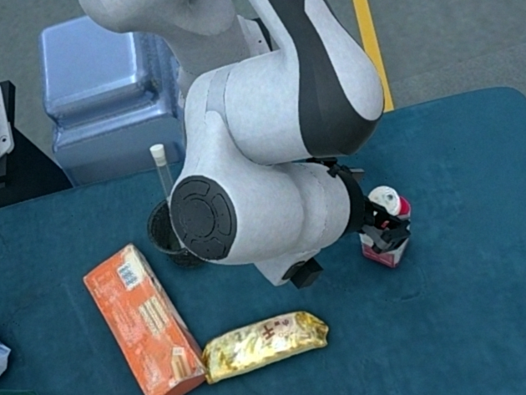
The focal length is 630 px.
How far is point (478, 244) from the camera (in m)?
0.920
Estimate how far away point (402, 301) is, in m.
0.904
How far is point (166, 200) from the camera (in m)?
0.944
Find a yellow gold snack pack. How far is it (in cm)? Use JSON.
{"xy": [290, 330], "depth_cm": 87.9}
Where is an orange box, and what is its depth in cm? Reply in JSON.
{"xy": [165, 342], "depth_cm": 88.3}
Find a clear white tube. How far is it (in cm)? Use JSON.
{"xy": [163, 169], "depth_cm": 90.3}
